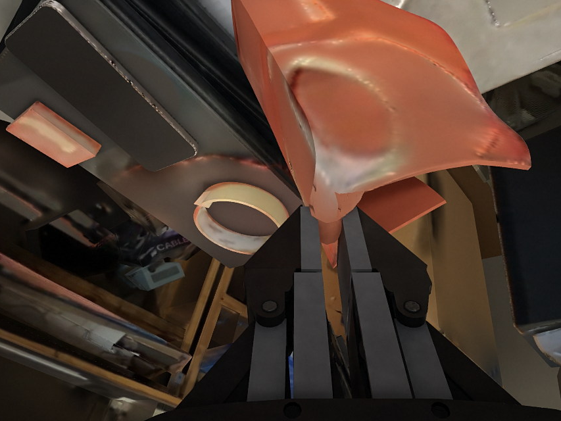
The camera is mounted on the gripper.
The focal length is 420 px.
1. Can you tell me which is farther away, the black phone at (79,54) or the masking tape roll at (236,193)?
the masking tape roll
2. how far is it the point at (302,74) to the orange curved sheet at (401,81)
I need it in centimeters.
~4.8 cm
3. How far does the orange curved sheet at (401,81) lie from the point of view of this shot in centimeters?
~20.3 cm
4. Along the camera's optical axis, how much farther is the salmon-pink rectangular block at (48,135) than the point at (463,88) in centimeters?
~19.6 cm
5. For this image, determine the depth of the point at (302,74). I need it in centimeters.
~20.5 cm
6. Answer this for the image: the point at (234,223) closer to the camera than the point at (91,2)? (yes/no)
no
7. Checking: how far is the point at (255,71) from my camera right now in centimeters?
~27.0 cm
